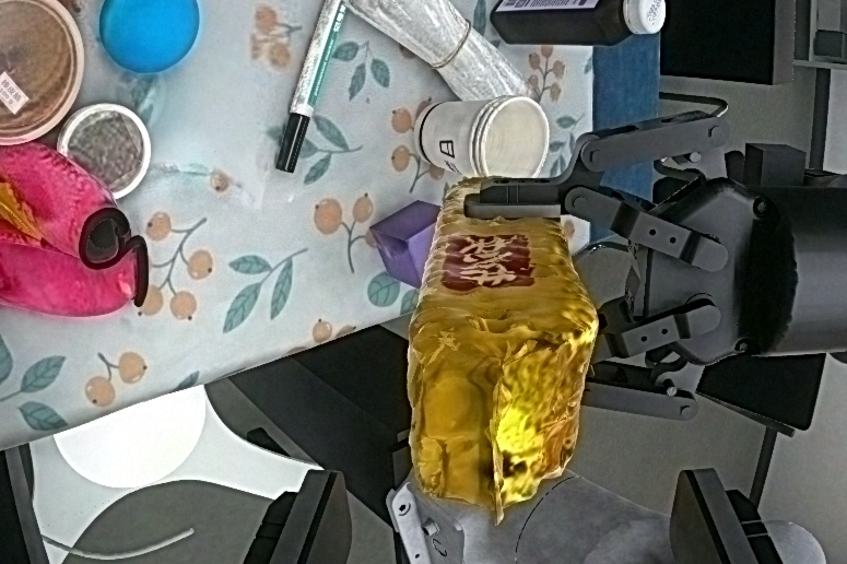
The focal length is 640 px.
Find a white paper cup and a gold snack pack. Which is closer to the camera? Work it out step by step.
White paper cup: at (453, 136), depth: about 49.0 cm
Gold snack pack: at (480, 444), depth: about 15.3 cm
Compare the depths: 15.3 < 49.0
Answer: gold snack pack
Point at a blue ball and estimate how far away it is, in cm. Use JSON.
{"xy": [152, 21], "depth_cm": 30.5}
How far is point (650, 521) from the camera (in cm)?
49.8
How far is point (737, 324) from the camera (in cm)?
26.1
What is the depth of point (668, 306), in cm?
25.8
